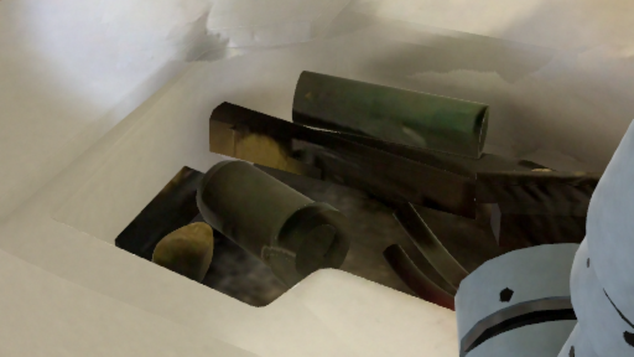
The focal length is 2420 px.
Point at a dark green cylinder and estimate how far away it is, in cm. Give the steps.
Position in the image: (452, 132)
Edges: (293, 96), (486, 132)
Size in the image = √((486 − 293)² + (132 − 96)²) = 196 px
Physical size ≈ 12.8 cm
Distance = focal length × physical size ÷ size in the image = 2420 × 12.8 ÷ 196 = 158.0 cm
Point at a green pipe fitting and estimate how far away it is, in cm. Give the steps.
Position in the image: (274, 212)
Edges: (250, 253), (293, 189)
Size in the image = √((293 − 250)² + (253 − 189)²) = 77 px
Physical size ≈ 4.8 cm
Distance = focal length × physical size ÷ size in the image = 2420 × 4.8 ÷ 77 = 150.9 cm
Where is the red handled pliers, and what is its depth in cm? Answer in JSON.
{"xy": [434, 249], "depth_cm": 148.9}
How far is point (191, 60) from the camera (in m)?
1.54
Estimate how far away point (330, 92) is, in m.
1.58
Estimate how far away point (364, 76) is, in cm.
161.1
